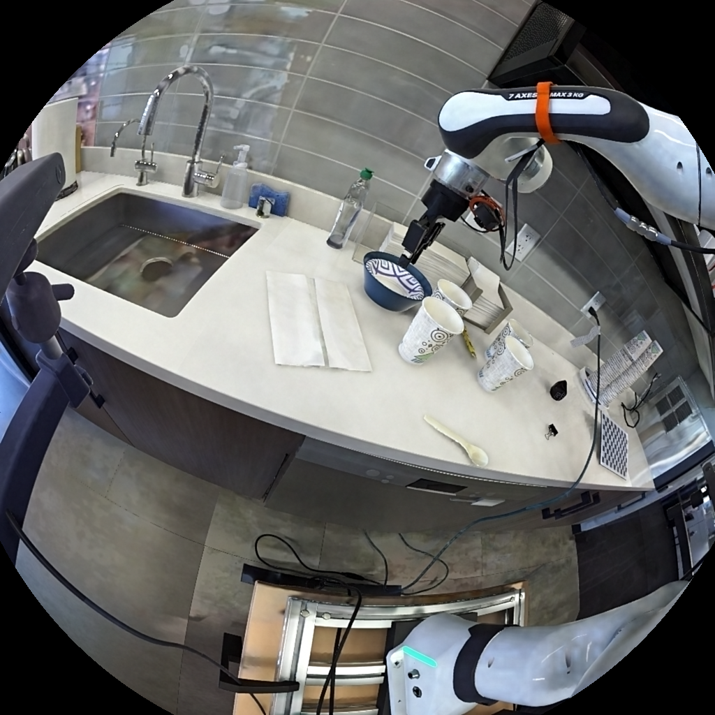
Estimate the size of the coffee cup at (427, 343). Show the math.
Physical span ≈ 13.2 cm
Edge pixels: (416, 365), (448, 304)
Span in pixels = √((448 - 416)² + (365 - 304)²) = 69 px
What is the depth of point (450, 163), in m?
0.343
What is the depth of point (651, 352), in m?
0.662
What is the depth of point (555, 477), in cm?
49.4
